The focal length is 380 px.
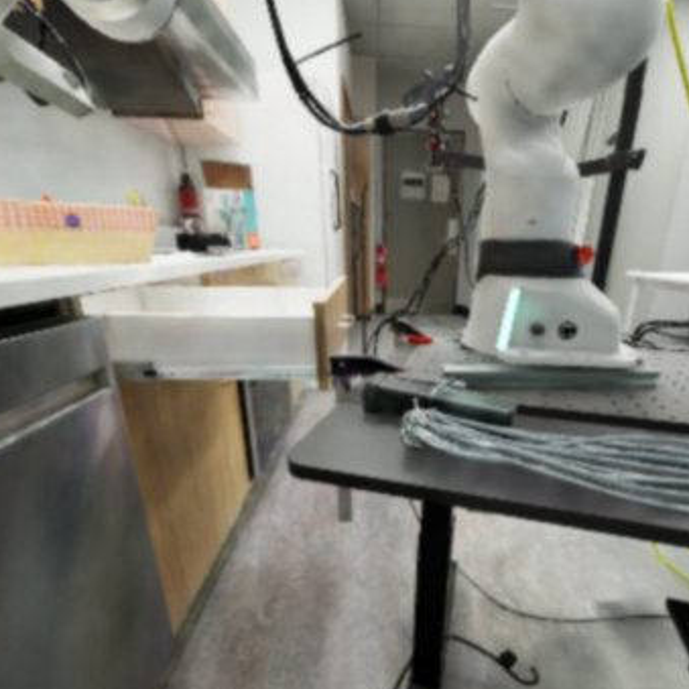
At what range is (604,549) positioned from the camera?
3.429 feet

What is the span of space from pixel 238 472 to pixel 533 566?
95.7 cm

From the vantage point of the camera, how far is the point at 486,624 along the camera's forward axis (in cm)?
85.8

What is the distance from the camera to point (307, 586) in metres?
1.038

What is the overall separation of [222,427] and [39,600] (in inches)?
24.74

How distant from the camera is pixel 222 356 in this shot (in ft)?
2.262

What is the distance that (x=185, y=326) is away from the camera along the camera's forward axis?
683mm

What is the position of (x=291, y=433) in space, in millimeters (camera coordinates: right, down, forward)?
(-214, 500, 1953)

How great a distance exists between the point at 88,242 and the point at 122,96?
1089mm

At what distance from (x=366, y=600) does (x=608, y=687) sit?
59.0cm

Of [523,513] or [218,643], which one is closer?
[523,513]

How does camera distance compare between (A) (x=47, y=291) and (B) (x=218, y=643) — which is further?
(B) (x=218, y=643)

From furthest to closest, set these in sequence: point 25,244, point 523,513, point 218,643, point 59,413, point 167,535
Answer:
point 218,643 > point 167,535 > point 25,244 > point 59,413 > point 523,513

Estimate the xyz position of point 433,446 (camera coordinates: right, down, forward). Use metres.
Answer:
(0.080, 0.090, 0.296)

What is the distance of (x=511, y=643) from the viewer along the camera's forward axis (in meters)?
0.805

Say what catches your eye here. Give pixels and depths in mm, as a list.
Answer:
- basket [25,242]: 723 mm

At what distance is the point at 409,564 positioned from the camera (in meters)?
1.076

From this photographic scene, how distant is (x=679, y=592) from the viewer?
2.860 ft
